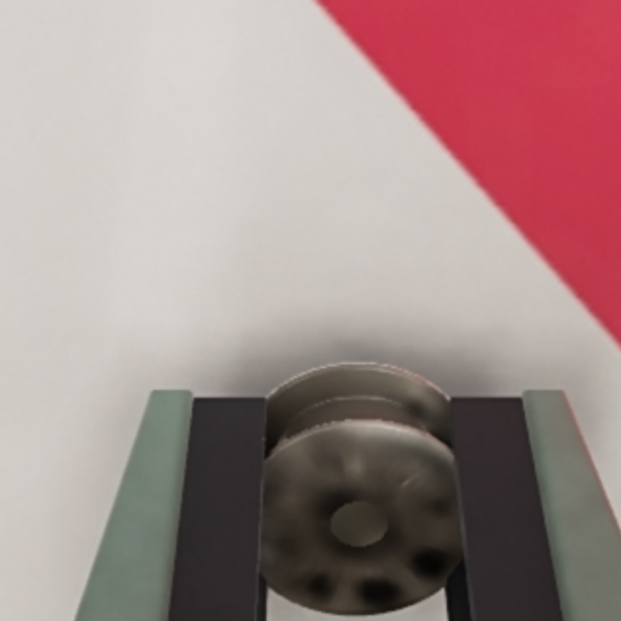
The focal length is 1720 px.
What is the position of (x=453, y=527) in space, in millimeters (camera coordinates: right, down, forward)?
(15, 23, 177)

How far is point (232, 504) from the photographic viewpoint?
16.2cm

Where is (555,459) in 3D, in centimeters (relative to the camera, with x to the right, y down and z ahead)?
(2.4, 1.5, 16.7)

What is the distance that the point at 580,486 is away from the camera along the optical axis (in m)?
0.163

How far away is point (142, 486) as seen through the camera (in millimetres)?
163

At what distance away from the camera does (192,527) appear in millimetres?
158

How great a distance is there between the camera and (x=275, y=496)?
0.573 feet

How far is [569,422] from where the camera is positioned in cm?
17.2

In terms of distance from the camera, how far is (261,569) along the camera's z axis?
180mm

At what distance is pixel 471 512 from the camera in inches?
6.32

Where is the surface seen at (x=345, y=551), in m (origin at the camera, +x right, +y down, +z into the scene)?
(0.004, 0.025, 0.179)

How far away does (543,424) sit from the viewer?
17.2 centimetres
